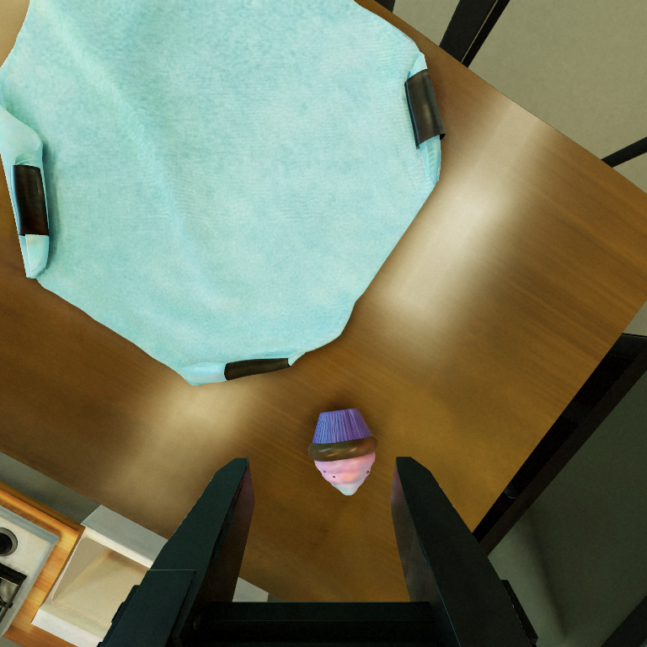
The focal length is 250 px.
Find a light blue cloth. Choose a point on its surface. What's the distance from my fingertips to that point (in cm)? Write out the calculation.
Where the fingertips would meet: pixel (323, 478), depth: about 9.9 cm
Light blue cloth: pixel (231, 189), depth: about 18.2 cm
Ahead = object depth - fingertip depth = 18.2 - 9.9 = 8.3 cm
Right of the fingertips: about -6.8 cm
Down from the fingertips: about -16.0 cm
Total distance = sqrt(ahead^2 + right^2 + down^2) = sqrt(8.3^2 + (-6.8)^2 + (-16.0)^2) = 19.3 cm
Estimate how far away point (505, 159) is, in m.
0.183
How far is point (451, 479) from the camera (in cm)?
21.1
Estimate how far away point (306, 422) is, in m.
0.205
